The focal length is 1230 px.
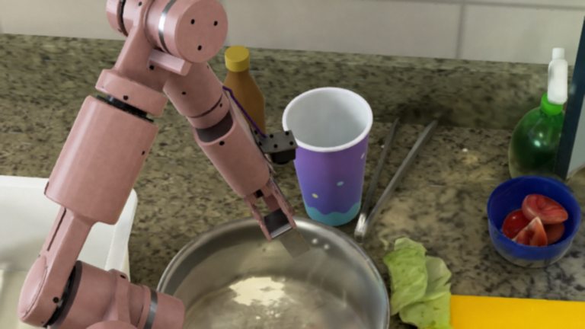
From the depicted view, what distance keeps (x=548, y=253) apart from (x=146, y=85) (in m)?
0.61

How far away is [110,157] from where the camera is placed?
3.324ft

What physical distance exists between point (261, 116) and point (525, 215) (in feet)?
1.12

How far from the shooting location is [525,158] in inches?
59.31

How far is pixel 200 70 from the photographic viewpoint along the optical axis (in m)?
1.11

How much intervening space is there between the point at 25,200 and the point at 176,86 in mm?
372

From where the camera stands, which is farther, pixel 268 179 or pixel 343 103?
pixel 343 103

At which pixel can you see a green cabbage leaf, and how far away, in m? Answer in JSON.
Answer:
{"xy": [409, 268], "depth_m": 1.422}

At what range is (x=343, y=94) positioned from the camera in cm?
147.2

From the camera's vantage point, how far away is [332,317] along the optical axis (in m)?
1.43

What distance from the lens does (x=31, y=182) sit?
1.39 meters

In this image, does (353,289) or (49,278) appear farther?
(353,289)

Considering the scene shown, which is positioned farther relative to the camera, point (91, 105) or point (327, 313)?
point (327, 313)

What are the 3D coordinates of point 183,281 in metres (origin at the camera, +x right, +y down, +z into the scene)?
(-0.123, 0.131, 1.383)

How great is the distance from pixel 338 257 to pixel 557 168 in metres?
0.28

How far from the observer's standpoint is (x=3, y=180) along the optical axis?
1.39 m

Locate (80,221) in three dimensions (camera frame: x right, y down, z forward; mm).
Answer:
(-175, 47, 1017)

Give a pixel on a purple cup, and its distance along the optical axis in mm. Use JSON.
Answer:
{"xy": [341, 135], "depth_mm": 1514}

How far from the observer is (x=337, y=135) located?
1.52 m
